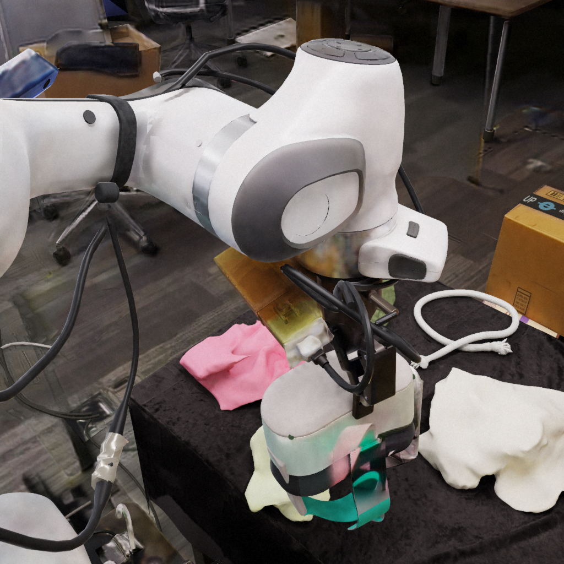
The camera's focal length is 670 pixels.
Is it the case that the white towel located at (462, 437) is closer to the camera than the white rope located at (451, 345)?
Yes.

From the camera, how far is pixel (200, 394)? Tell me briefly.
Roughly 43.1 inches from the viewpoint.

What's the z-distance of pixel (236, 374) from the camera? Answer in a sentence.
I'd say 42.6 inches.

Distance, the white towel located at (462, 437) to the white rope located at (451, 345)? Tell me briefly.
Roughly 8.9 inches.

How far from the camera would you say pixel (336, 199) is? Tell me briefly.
About 17.9 inches from the camera.

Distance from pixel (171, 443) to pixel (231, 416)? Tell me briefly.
roughly 4.1 inches

